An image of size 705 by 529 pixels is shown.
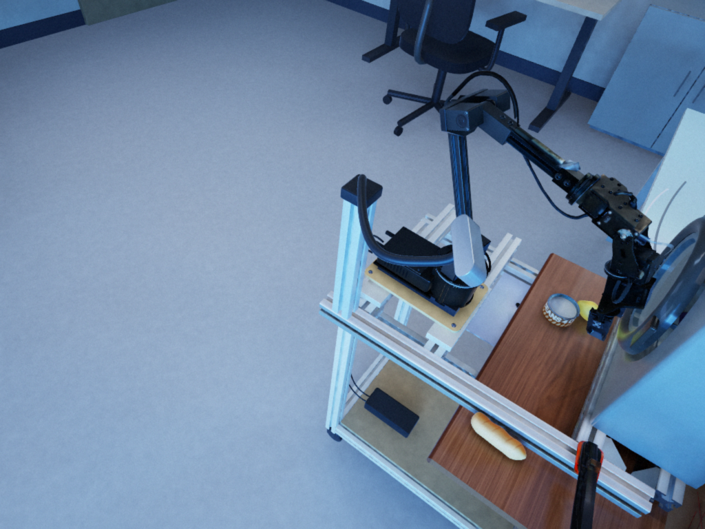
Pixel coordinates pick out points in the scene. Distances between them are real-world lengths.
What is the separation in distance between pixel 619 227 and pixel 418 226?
0.601 m

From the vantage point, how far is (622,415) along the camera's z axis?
2.340 feet

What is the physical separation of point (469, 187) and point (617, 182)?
0.715 feet

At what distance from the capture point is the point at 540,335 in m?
0.936

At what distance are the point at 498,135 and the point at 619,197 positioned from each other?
174 mm

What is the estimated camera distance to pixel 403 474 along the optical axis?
132.5 centimetres

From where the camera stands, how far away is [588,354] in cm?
91.7

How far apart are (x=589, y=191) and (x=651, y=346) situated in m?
0.401

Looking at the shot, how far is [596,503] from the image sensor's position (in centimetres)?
72.6

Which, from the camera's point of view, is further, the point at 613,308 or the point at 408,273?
the point at 408,273

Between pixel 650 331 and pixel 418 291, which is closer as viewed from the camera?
pixel 650 331

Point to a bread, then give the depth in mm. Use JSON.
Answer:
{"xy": [483, 429], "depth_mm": 763}

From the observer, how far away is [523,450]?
0.748 m

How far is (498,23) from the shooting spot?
2.195 meters

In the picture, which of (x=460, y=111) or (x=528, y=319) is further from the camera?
(x=528, y=319)

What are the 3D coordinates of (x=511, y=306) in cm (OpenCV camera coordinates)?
(35.7, 9.5, 103.2)

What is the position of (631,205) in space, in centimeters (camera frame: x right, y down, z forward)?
(34.7, -7.3, 57.2)

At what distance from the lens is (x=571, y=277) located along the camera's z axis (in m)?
1.055
